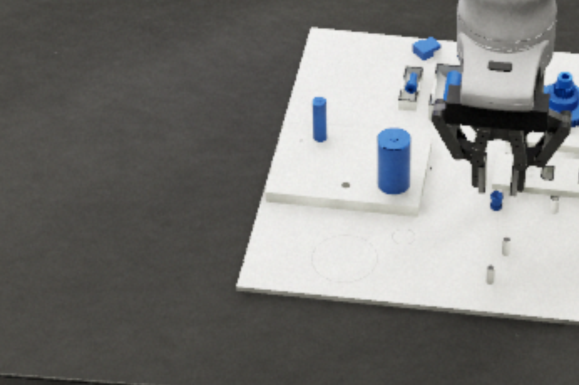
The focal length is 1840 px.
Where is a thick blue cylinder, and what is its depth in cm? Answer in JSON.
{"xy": [399, 153], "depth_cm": 174.4}
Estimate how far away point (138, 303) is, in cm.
168.0
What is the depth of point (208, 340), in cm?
165.2
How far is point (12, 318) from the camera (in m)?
1.656
